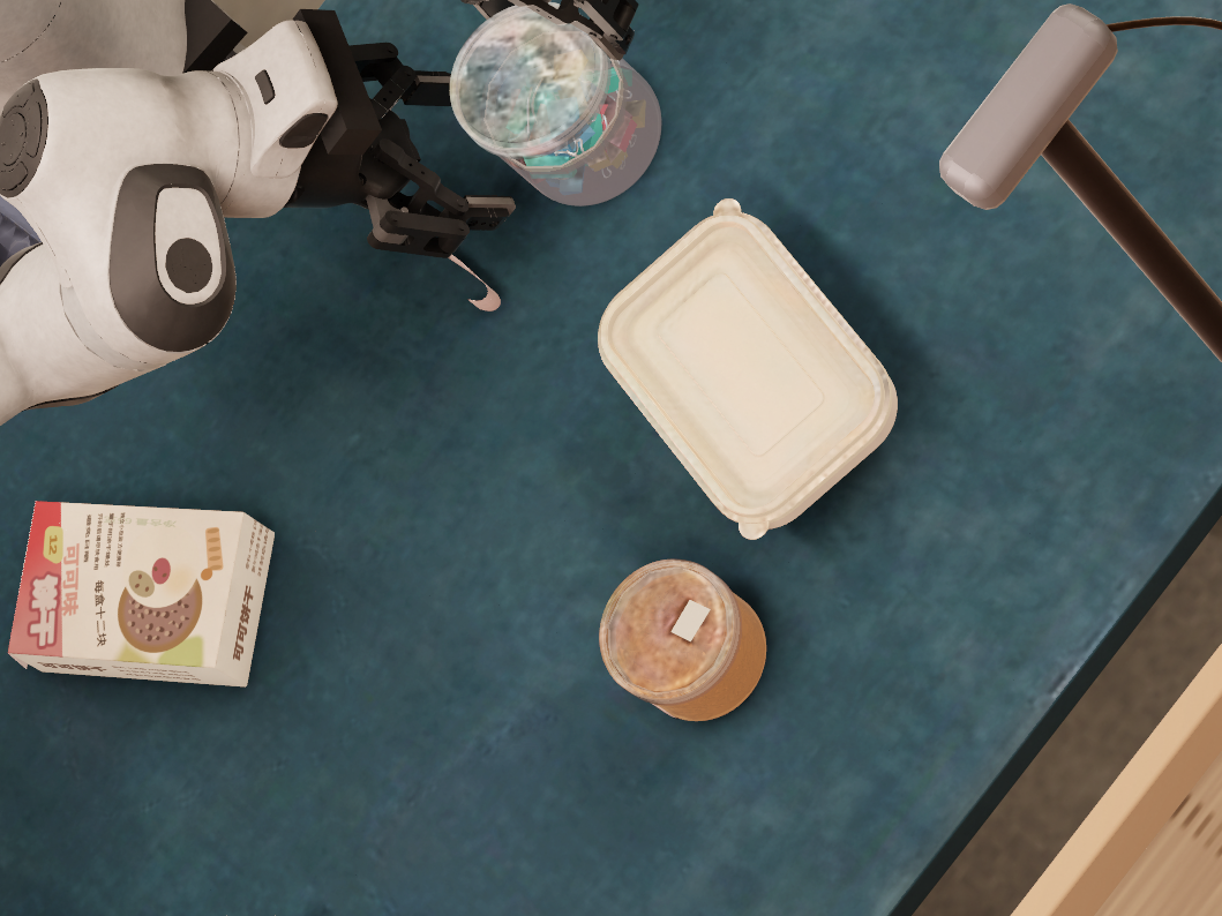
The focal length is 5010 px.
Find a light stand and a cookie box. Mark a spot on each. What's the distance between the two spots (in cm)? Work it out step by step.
Light stand: at (1061, 58), depth: about 200.8 cm
Cookie box: at (94, 593), depth: about 313.4 cm
Difference in the image plane: about 56.6 cm
Depth difference = 313.4 - 200.8 = 112.6 cm
Distance = sqrt(difference in the image plane^2 + depth difference^2) = sqrt(56.6^2 + 112.6^2) = 126.0 cm
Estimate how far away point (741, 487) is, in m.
2.953
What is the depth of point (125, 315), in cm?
291.2
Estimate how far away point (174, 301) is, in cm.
291.3
